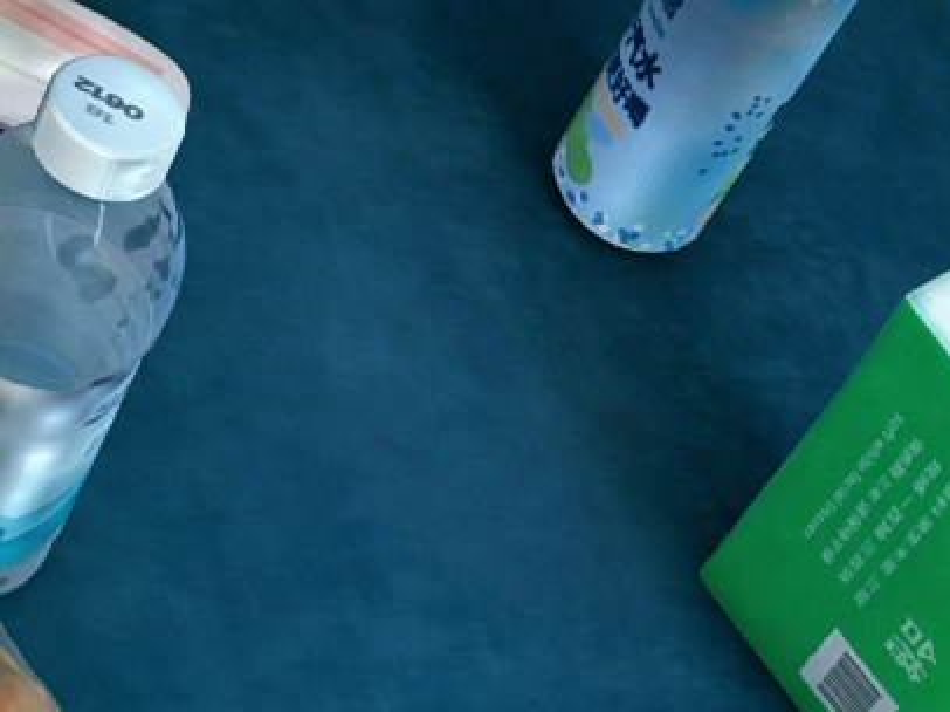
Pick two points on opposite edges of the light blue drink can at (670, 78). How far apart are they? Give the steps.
Real size ≈ 5.5 cm
Edge pixels: (617, 43), (760, 140)
Size in pixels = √((760 − 617)² + (140 − 43)²) = 173 px
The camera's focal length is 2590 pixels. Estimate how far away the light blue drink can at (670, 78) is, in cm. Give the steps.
Depth = focal length × real size ÷ size in pixels = 2590 × 5.5 ÷ 173 = 82.3 cm
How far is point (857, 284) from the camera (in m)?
0.893
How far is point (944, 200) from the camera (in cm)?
94.3
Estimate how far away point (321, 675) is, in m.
0.697
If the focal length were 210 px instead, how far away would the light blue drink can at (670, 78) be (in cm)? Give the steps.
Depth = focal length × real size ÷ size in pixels = 210 × 5.5 ÷ 173 = 6.7 cm
